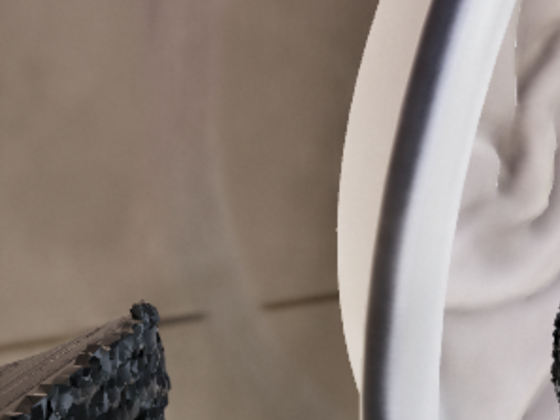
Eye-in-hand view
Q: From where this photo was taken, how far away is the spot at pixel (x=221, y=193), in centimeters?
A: 26 centimeters.
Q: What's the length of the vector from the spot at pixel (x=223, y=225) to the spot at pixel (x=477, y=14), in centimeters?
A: 13 centimeters.
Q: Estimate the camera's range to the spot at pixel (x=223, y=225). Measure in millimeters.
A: 268 millimeters.
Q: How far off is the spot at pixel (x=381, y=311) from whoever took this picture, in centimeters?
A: 15 centimeters.
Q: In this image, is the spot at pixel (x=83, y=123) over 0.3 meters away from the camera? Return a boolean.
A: False
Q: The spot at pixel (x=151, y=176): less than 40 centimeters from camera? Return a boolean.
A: True
